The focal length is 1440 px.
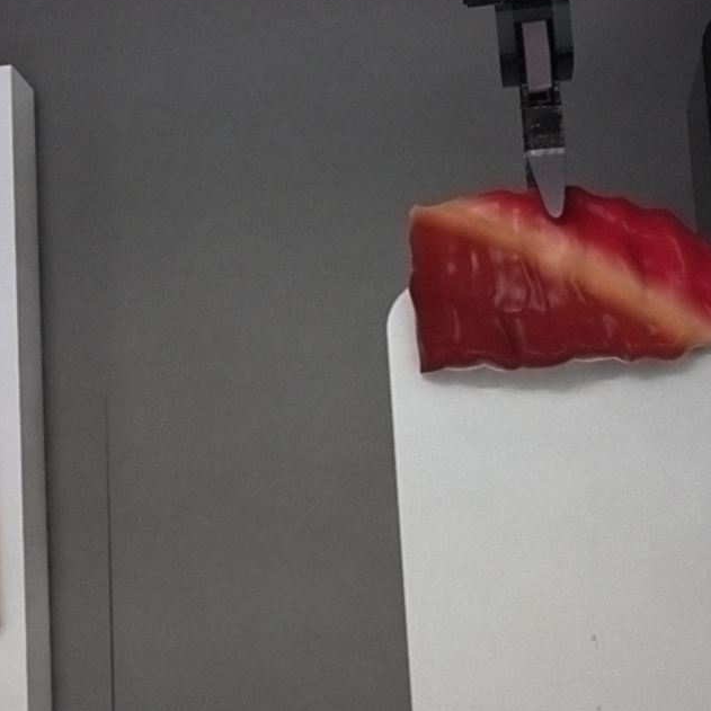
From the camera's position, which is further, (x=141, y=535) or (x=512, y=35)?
(x=141, y=535)

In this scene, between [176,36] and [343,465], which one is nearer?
[343,465]

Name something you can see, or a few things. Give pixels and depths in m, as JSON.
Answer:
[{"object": "red package", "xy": [482, 298], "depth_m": 1.055}]

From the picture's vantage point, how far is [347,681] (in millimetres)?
1829

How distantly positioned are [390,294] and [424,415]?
2.765 ft

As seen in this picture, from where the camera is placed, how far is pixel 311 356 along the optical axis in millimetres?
1921

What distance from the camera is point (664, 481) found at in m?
1.059

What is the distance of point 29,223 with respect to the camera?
6.466 ft

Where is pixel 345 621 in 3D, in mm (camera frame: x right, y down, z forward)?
(-13, 342, 1844)

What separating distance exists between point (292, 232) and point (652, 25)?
563mm

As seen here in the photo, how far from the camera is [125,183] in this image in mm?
2004

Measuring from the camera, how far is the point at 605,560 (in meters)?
1.052

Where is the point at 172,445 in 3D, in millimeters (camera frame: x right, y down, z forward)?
(-244, 121, 1919)

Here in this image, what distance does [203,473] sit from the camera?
6.254 feet

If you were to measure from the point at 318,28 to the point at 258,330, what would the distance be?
438mm

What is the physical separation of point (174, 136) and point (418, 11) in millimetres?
381

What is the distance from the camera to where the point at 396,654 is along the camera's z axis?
1828mm

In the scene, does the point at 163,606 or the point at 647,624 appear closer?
the point at 647,624
